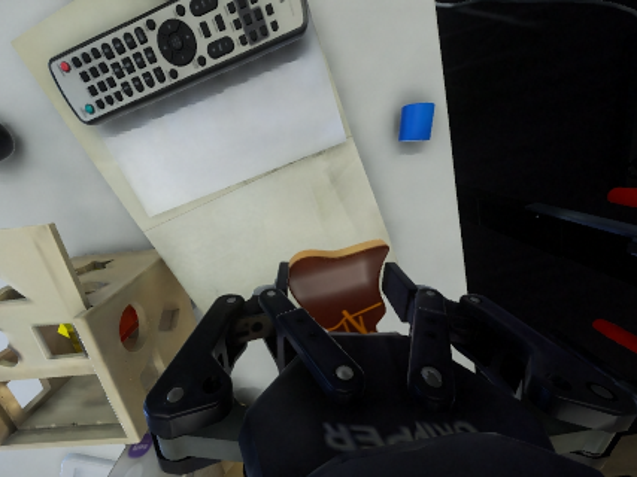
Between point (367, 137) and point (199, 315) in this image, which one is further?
point (199, 315)

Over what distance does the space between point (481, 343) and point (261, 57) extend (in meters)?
0.255

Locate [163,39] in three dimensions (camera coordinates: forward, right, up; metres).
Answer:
(0.176, -0.118, 0.151)

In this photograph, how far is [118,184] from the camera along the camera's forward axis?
22.9 centimetres

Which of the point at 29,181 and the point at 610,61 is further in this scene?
the point at 610,61

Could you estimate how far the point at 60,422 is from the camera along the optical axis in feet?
0.720

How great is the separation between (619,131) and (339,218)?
1.464 meters

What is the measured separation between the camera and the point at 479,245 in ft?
3.898

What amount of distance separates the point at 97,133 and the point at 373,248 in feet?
0.884

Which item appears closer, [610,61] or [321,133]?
[321,133]

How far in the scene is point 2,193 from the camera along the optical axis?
0.258 metres

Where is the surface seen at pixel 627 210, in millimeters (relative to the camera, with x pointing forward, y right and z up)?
(1186, 1349, 122)

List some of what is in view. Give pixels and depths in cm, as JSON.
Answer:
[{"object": "short blue cylinder", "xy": [416, 130], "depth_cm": 24.8}]

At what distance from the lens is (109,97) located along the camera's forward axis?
7.26 inches

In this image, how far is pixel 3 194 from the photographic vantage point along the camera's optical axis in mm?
258

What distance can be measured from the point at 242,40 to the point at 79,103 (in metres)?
0.144

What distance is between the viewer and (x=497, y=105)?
985 mm

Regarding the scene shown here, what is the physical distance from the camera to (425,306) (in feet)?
0.370
